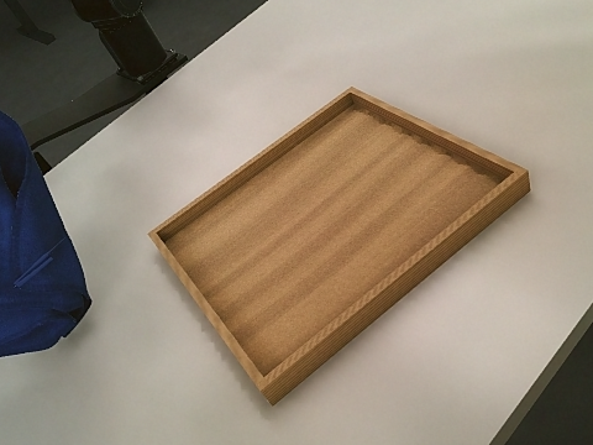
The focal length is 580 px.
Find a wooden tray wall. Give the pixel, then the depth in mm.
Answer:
[415,266], 474 mm

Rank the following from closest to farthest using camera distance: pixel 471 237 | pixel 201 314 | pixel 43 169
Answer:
pixel 471 237 < pixel 201 314 < pixel 43 169

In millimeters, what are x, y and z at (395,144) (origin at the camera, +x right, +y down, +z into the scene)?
(105, -83, 611)

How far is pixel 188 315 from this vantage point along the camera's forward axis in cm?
56.1

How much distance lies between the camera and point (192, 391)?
1.632ft

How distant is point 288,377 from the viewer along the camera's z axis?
453mm

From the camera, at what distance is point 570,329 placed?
413 mm

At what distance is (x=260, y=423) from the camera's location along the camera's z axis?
45.2 cm

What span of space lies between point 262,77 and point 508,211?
1.474 feet

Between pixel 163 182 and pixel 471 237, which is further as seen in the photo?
pixel 163 182

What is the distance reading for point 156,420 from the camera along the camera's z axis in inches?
19.29

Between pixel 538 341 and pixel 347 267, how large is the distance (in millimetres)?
170

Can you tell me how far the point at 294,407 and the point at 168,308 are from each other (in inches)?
7.37

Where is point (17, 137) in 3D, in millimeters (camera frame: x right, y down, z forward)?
(-238, -72, 501)

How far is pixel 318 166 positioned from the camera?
63.3 centimetres

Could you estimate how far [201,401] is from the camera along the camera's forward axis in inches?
19.16

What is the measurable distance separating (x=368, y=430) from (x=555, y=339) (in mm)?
148

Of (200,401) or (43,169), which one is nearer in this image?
(200,401)
